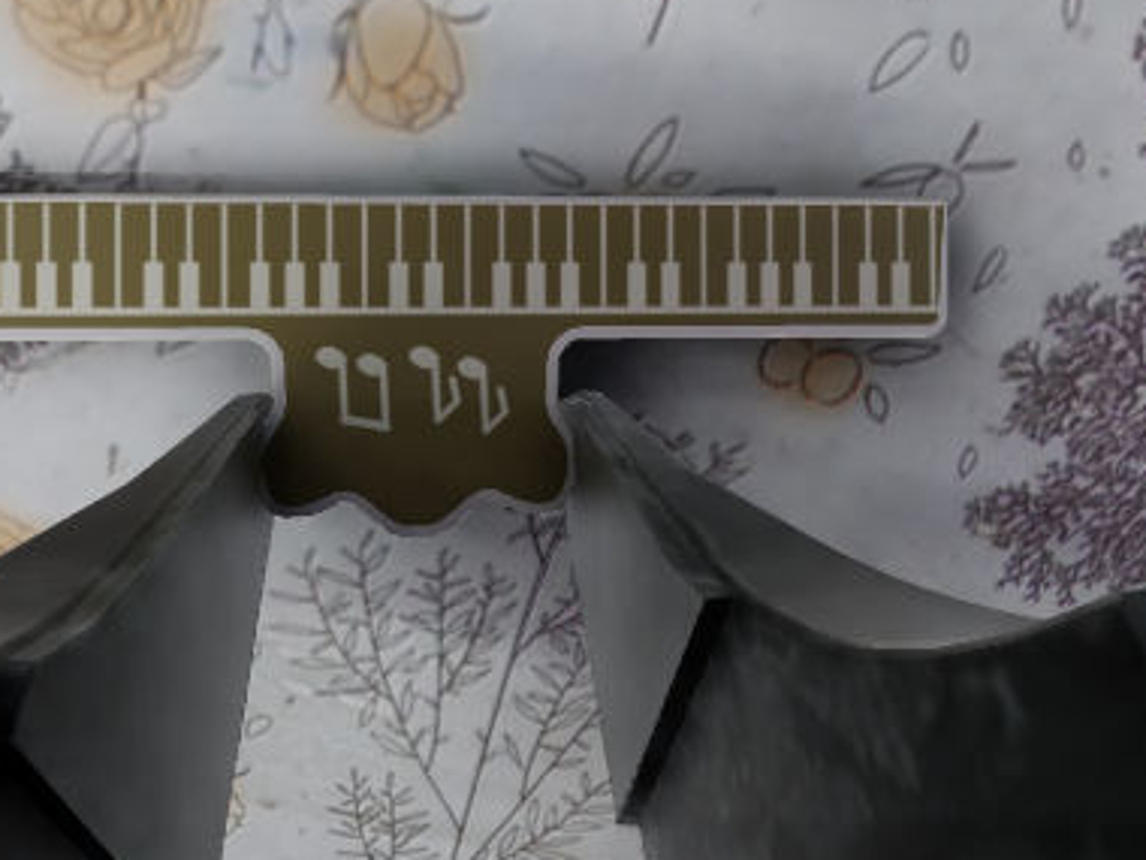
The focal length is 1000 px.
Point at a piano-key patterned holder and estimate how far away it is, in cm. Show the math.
Location: (390, 375)
Endpoints: (396, 534), (398, 196)
Apparent span = sqrt((398 - 396)^2 + (534 - 196)^2) = 338 px
Real span: about 4.6 cm
Depth = focal length * real span / apparent span = 1000 * 4.6 / 338 = 13.6 cm
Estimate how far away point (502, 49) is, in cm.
13.8
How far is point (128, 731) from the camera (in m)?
0.081
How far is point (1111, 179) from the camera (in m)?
0.146
